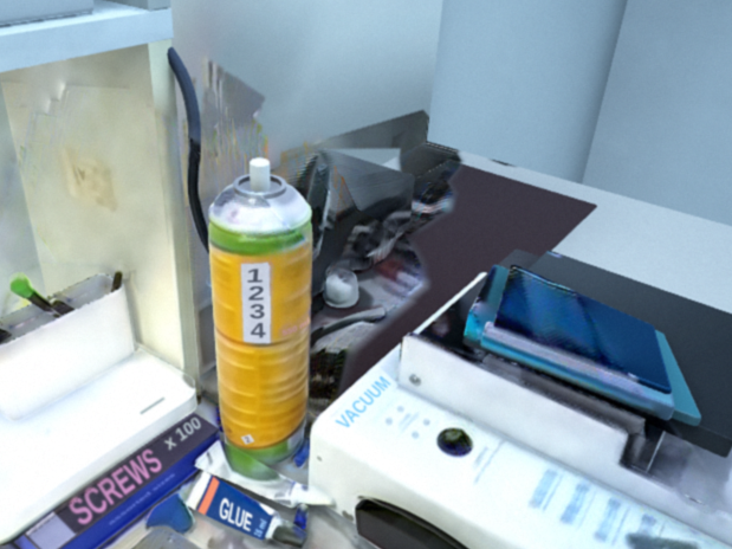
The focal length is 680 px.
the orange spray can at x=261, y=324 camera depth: 42.5 cm
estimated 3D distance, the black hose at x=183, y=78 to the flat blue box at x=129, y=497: 26.8 cm
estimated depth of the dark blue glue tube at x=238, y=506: 44.3 cm
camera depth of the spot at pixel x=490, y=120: 133.4 cm
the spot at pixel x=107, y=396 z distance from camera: 47.5 cm
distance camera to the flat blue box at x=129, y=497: 43.7 cm
